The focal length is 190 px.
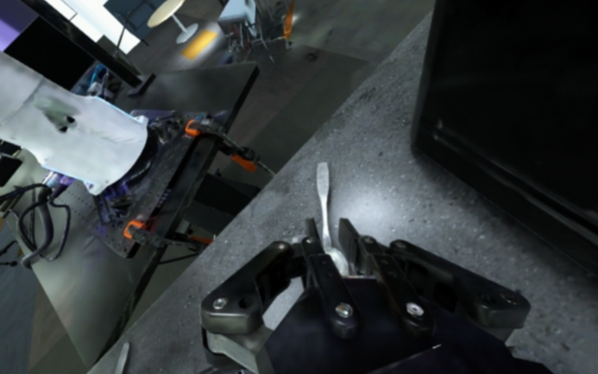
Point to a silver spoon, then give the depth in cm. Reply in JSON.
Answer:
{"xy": [336, 256], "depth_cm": 20.9}

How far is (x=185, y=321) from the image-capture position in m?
0.24

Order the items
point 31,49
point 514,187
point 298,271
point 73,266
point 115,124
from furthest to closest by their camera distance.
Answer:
1. point 31,49
2. point 73,266
3. point 115,124
4. point 514,187
5. point 298,271

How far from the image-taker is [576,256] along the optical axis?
0.437 ft

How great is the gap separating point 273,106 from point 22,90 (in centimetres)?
175.8

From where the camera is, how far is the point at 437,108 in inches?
6.03

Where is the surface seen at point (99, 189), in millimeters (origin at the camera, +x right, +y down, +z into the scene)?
(-386, 5, 370)

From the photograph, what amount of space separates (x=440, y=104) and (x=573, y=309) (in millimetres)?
177

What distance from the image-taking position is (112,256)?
0.35 metres

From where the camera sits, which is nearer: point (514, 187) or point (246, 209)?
point (514, 187)

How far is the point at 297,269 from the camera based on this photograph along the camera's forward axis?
0.12m

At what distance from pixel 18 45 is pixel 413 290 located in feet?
3.50

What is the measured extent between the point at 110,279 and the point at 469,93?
0.52 metres

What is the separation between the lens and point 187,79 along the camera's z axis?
0.52 m

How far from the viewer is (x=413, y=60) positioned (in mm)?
283

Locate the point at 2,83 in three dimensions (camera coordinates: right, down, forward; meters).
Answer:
(-0.379, -0.132, 0.245)

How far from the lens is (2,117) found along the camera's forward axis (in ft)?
0.83

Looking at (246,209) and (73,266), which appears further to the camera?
(73,266)
